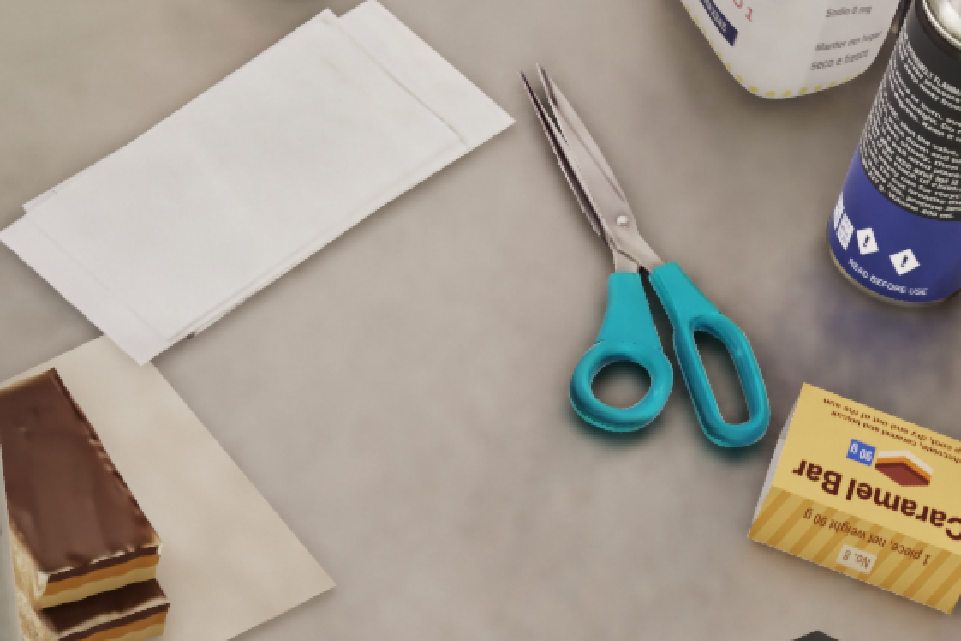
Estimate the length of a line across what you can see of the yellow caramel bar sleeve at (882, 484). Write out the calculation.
True size ≈ 7.5 cm
Edges: (848, 575), (906, 421)
Size in pixels = sqrt((906 - 848)^2 + (575 - 421)^2) = 165 px
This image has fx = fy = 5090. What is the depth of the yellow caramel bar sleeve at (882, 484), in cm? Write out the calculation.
Distance = focal length * true size / size in pixels = 5090 * 7.5 / 165 = 231.4 cm
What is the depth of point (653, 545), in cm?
217.7
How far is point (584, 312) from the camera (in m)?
2.250
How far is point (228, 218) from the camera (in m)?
2.243
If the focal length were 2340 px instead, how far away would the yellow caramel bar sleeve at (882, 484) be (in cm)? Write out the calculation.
Distance = focal length * true size / size in pixels = 2340 * 7.5 / 165 = 106.4 cm
